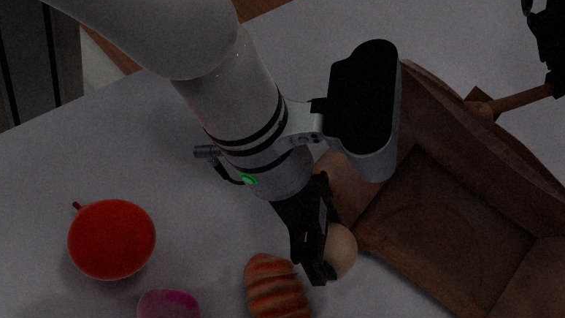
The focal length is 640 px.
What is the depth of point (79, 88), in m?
1.101
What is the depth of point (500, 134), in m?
0.616
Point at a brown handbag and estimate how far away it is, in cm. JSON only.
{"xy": [455, 198], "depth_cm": 81.8}
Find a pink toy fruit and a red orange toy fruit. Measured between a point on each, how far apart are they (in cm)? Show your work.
Pink toy fruit: at (173, 316), depth ≈ 59.9 cm
Red orange toy fruit: at (125, 238), depth ≈ 59.8 cm
Difference in the image plane ≈ 8.5 cm
Depth difference = 59.9 - 59.8 = 0.1 cm
Straight-line distance = √(difference in the image plane² + depth difference²) = √(8.5² + 0.1²) = 8.5 cm
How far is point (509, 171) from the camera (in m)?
0.838
